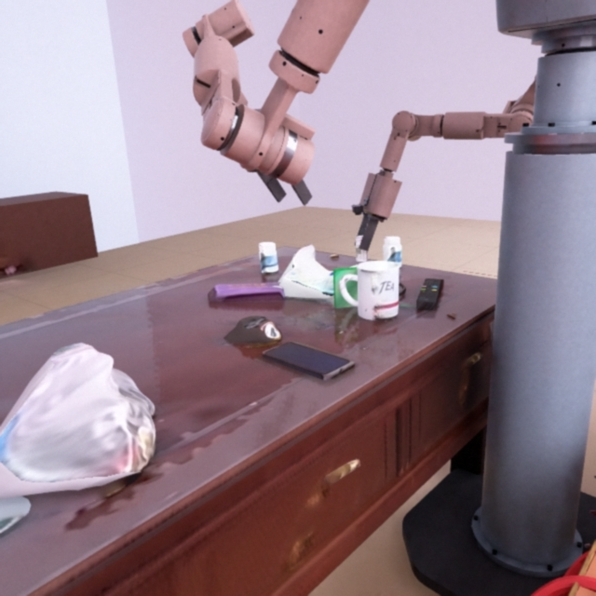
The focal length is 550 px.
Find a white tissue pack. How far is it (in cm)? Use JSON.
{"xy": [304, 281], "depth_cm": 119.4}
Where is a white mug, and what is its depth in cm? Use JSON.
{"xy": [377, 291], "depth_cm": 104.5}
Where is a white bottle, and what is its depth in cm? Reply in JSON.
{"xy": [264, 252], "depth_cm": 141.6}
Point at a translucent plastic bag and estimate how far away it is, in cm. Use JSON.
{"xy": [87, 405], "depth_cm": 64.0}
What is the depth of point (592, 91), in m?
0.822
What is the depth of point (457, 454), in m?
1.357
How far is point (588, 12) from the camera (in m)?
0.727
